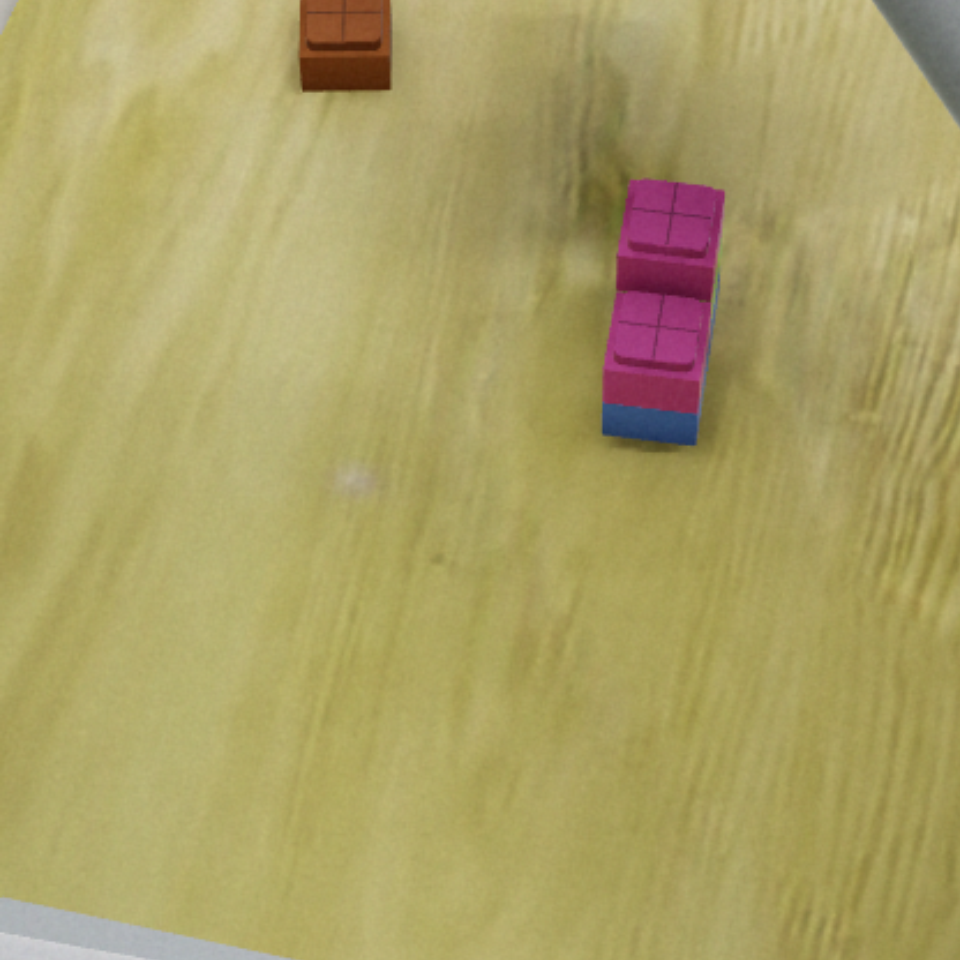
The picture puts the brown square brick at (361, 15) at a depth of 1.3 meters.
